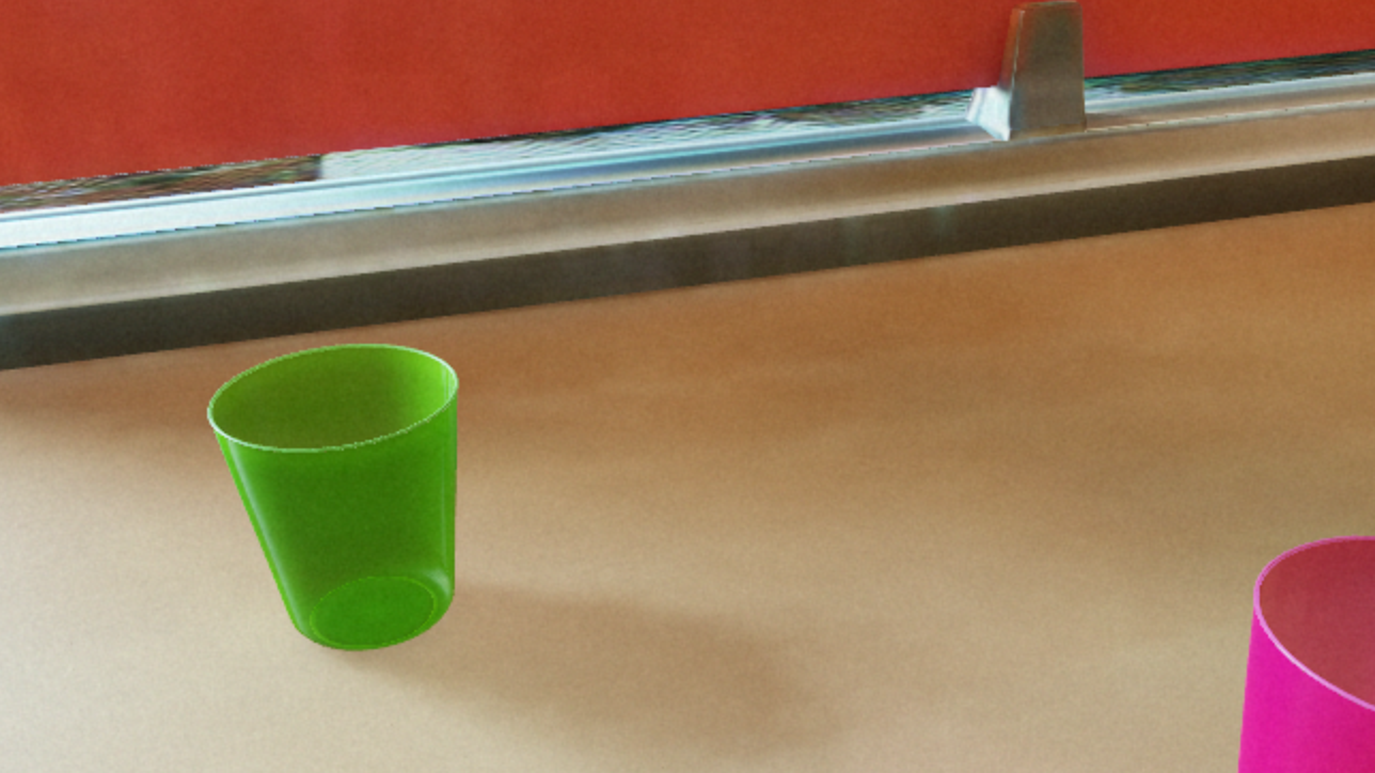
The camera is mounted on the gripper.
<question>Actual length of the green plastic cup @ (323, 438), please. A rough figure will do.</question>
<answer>Around 4 in</answer>
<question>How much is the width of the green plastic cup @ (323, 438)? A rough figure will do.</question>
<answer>Around 3 in</answer>
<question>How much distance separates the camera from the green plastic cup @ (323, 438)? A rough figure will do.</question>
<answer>Around 17 in</answer>
